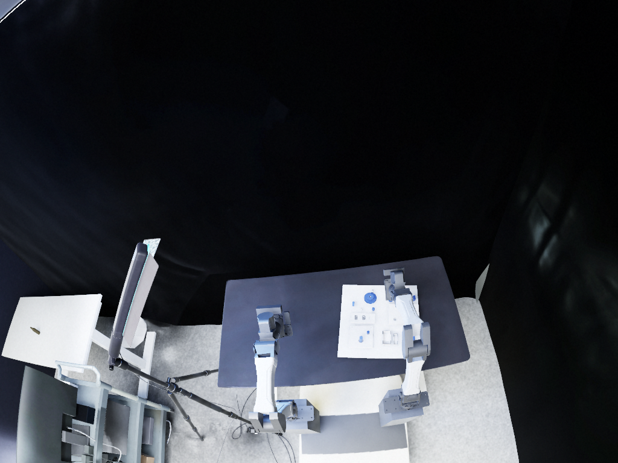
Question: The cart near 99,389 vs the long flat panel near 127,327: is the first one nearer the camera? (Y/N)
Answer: N

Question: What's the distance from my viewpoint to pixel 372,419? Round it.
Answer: 1.6 metres

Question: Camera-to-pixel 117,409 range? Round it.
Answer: 1.4 metres

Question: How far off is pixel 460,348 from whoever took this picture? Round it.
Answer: 1.2 metres

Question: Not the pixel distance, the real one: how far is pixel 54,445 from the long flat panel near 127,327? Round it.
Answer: 1.0 metres

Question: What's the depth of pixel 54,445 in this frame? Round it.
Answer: 0.9 metres

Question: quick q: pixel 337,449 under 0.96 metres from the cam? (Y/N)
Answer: N

